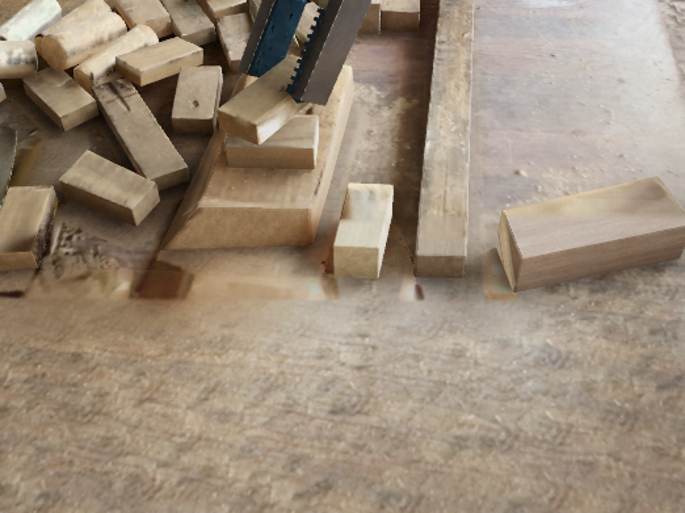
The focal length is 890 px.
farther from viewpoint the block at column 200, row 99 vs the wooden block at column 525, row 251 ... the block
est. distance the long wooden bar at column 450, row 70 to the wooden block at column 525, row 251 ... 0.14 m
